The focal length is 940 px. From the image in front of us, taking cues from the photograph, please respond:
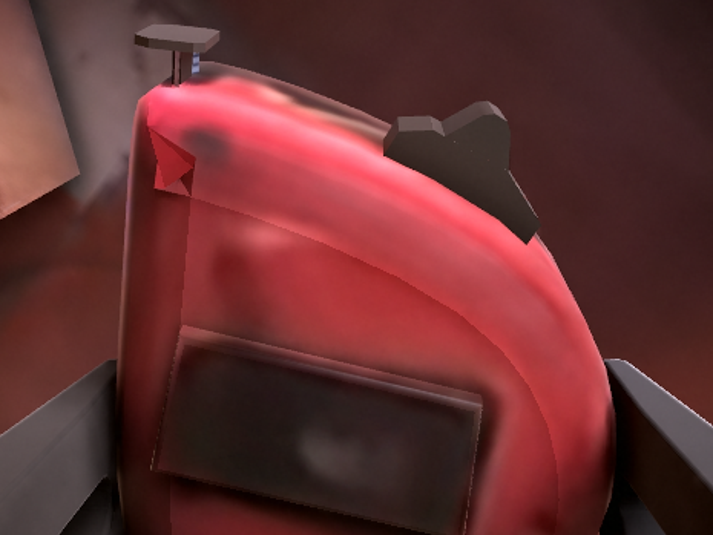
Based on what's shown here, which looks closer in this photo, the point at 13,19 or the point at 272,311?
the point at 272,311

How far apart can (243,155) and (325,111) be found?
0.020 meters

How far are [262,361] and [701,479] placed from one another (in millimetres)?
42

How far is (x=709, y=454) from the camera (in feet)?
0.282

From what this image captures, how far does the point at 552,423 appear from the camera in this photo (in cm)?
9.7

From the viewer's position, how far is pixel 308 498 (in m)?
0.098

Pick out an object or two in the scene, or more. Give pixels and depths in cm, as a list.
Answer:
- red tape measure (419, 411): 9.4 cm

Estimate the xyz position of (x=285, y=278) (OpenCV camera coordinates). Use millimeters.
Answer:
(-7, 1, 92)

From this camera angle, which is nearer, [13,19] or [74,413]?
[74,413]

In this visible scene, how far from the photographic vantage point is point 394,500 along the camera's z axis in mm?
98

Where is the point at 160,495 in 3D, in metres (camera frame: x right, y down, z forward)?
(-0.021, 0.025, 0.102)

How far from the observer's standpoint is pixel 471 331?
9.4cm

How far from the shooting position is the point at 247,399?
0.309ft

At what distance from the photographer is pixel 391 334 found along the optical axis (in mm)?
94

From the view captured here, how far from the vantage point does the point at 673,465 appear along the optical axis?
8.8 cm
